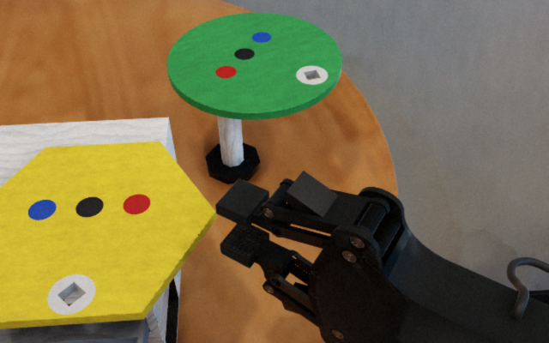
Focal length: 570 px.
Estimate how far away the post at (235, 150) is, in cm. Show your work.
Actual size ≈ 4.1 cm
Edges: (226, 183), (241, 131)
Size in the image = √((241 − 226)² + (183 − 131)²) = 54 px
Depth = focal length × actual size / size in the image = 570 × 4.1 / 54 = 43.3 cm
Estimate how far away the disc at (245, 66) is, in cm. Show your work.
Actual size ≈ 11.8 cm
Edges: (166, 66), (341, 66)
Size in the image = 341 − 166 = 175 px
Depth = focal length × actual size / size in the image = 570 × 11.8 / 175 = 38.4 cm
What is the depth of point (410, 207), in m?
0.982
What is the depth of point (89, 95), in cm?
50.4
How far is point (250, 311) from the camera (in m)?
0.350
